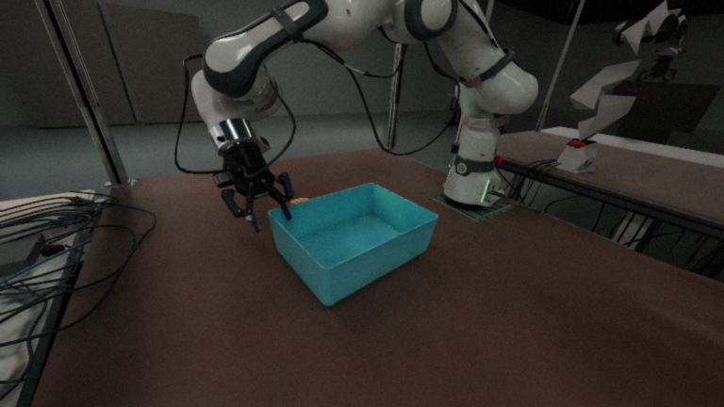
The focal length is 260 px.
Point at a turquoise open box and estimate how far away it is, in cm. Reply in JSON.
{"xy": [342, 264], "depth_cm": 44.3}
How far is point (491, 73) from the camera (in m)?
0.656
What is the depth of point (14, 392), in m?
0.345
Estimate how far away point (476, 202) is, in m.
0.845
